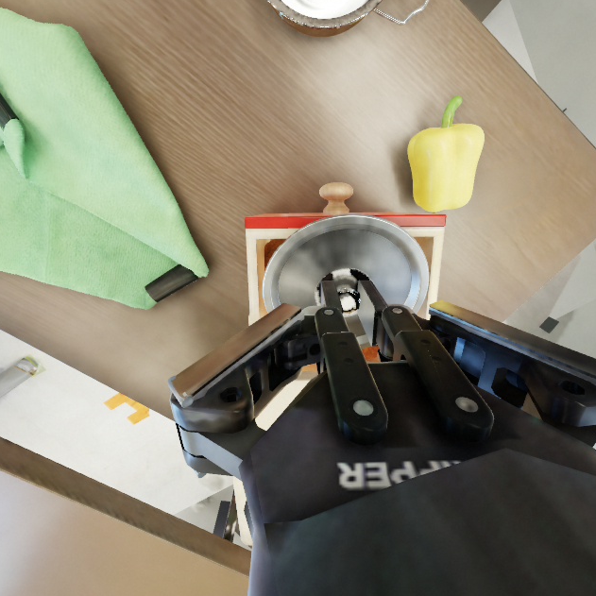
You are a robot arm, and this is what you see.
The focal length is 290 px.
farther of the surface at (503, 302) and the yellow bell pepper seen at (440, 183): the surface at (503, 302)
depth of the green cloth seen at (76, 166): 22.3 centimeters
the surface at (418, 249) depth from viewpoint: 15.5 centimeters
the surface at (165, 34) distance from lens: 19.4 centimeters
